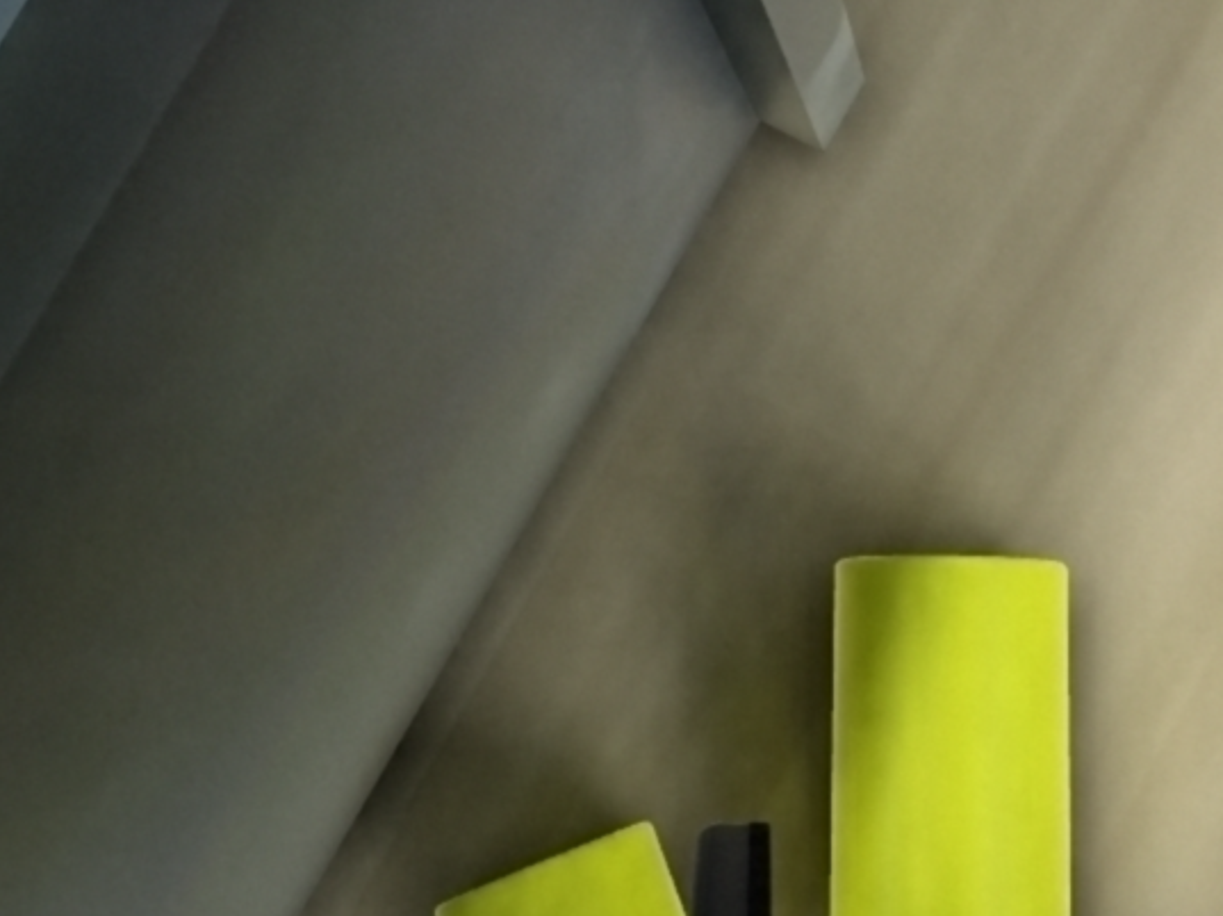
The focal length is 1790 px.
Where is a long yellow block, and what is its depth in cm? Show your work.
Pixel: (905, 753)
Edges: (831, 822), (1070, 822)
Span in the image = 1070 - 831 = 239 px
Real span: about 2.9 cm
Depth = focal length * real span / span in the image = 1790 * 2.9 / 239 = 21.7 cm
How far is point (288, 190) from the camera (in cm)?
13.8
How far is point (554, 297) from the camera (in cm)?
21.2
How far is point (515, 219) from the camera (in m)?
0.187
